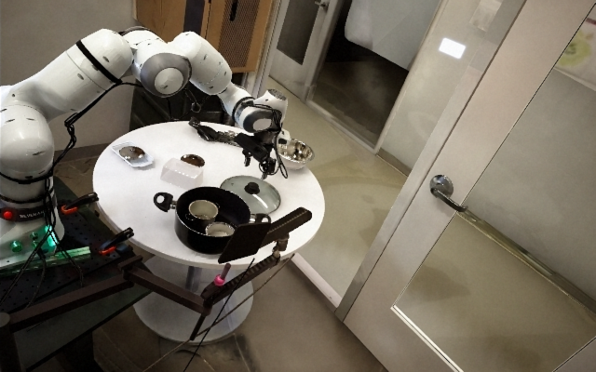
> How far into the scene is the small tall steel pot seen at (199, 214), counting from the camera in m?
Approx. 1.40 meters
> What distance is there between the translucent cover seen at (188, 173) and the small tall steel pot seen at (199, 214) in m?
Approx. 0.18 meters
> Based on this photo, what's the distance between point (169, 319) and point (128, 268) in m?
Approx. 1.08 meters
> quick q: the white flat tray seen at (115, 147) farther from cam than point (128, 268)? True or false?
True
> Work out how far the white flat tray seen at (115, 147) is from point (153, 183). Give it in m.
Approx. 0.25 meters
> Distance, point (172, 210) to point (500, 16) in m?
Approx. 1.25 meters
